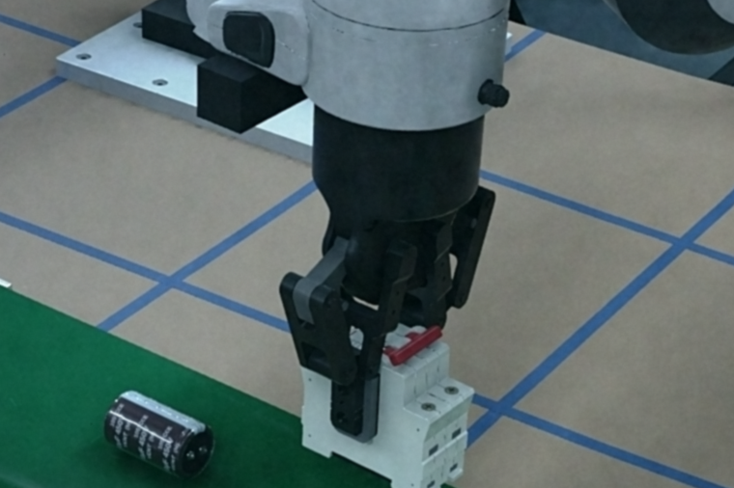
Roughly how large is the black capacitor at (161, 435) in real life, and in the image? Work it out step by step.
Actual span ≈ 5.8 cm
Edges: (108, 410), (209, 459)
Apparent span = √((209 - 108)² + (459 - 410)²) = 112 px
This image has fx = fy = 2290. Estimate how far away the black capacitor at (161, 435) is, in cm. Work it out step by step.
Depth = focal length × actual span / apparent span = 2290 × 5.8 / 112 = 118.6 cm
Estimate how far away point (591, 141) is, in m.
1.672
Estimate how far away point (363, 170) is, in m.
0.983
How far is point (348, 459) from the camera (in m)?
1.100
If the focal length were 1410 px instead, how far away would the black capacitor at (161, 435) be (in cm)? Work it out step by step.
Depth = focal length × actual span / apparent span = 1410 × 5.8 / 112 = 73.0 cm
